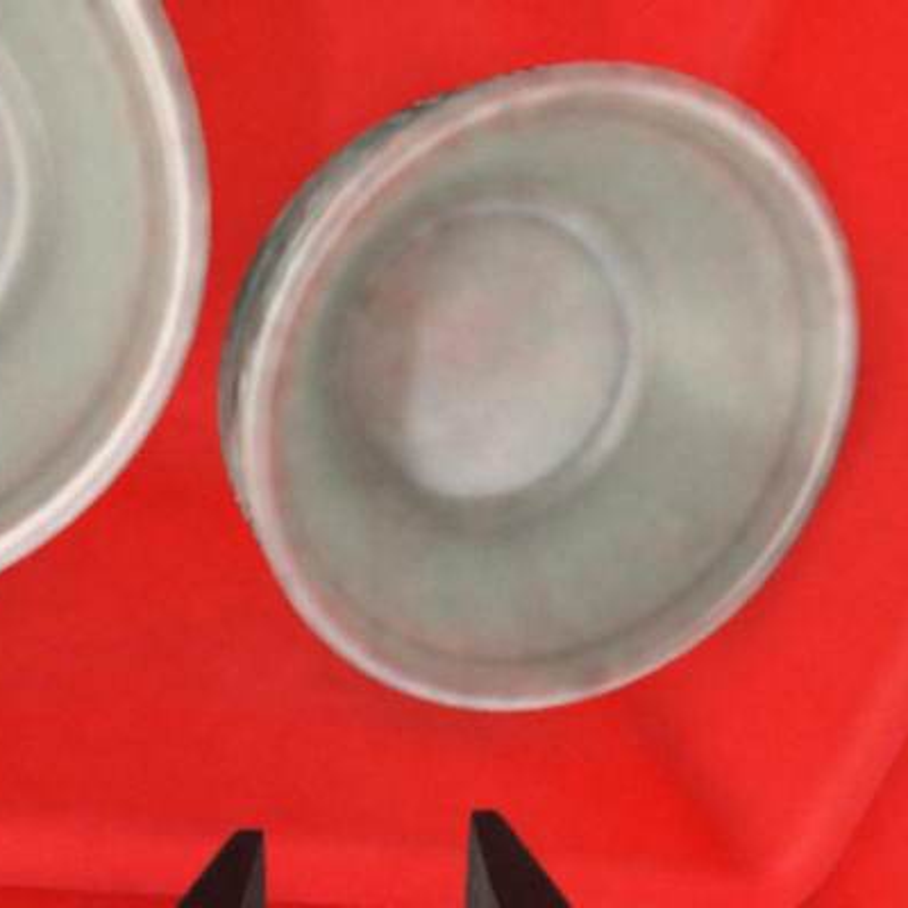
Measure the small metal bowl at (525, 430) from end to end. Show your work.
Physical span ≈ 14.4 cm
Edge pixels: (311, 626), (792, 145)
Span in the image = √((792 - 311)² + (626 - 145)²) = 680 px
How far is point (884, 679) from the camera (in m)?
0.221
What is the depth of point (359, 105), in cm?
26.3
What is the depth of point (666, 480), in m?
0.266
